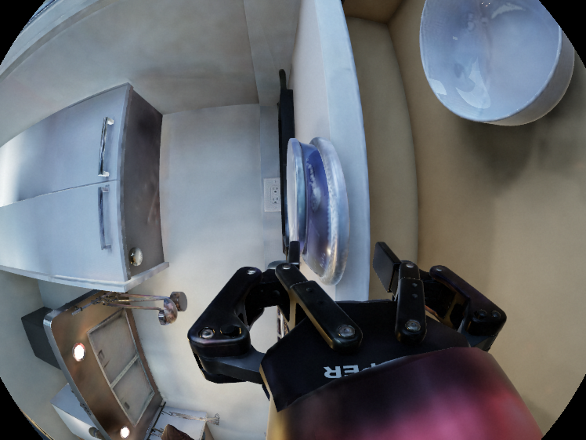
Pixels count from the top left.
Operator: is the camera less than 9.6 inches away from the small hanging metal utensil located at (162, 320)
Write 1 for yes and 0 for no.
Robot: 0
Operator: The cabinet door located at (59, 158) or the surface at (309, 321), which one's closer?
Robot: The surface at (309, 321) is nearer.
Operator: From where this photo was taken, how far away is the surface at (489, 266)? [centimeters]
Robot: About 19.2 centimeters from the camera.
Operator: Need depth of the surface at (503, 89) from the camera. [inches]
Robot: Looks like 5.4 inches.
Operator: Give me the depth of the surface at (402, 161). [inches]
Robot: 13.3 inches.
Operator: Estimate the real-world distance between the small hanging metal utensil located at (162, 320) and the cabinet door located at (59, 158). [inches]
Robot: Approximately 26.1 inches.
